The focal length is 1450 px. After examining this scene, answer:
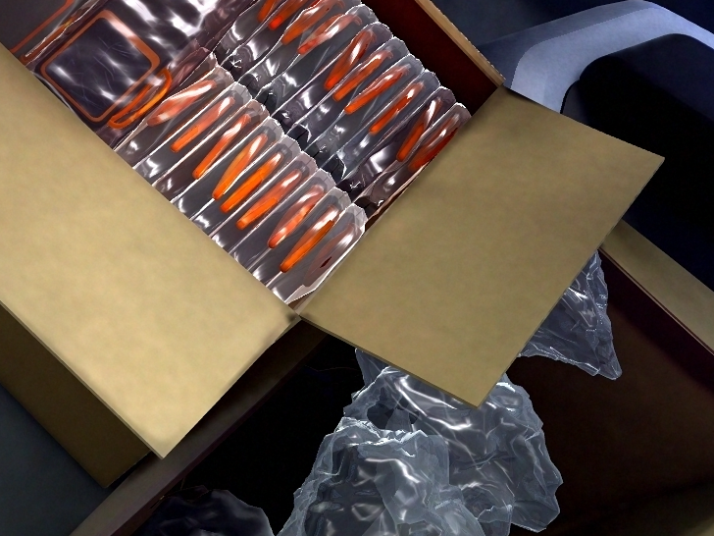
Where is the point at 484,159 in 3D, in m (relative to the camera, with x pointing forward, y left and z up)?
(1.193, -0.104, 0.089)

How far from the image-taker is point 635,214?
1.612 meters

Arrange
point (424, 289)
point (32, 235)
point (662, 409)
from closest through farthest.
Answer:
point (32, 235)
point (424, 289)
point (662, 409)

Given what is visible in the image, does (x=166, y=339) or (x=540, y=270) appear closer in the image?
(x=166, y=339)

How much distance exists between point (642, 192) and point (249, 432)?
0.555 metres

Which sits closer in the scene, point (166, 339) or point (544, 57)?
point (166, 339)

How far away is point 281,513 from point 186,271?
1.058ft

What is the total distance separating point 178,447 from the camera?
1.344 metres

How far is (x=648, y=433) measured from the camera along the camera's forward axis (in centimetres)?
142.7

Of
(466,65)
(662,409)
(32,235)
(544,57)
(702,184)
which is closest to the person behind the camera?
(32,235)

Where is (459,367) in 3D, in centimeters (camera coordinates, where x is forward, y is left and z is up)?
(104.8, -7.4, -7.2)

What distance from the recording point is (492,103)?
1.237 m

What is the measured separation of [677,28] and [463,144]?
63.6cm

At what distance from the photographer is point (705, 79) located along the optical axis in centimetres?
156.8

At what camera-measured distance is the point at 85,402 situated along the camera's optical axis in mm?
1442

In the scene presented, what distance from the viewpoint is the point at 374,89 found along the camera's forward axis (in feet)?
4.097

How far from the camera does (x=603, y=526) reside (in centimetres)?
151.6

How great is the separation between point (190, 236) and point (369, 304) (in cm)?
14.3

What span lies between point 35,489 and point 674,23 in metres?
0.917

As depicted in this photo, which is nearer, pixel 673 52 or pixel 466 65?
pixel 466 65

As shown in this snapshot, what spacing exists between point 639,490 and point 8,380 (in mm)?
675

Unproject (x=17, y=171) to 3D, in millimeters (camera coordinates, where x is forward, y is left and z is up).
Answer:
(1032, 241, 69)

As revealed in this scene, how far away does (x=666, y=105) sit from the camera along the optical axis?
1.543 m
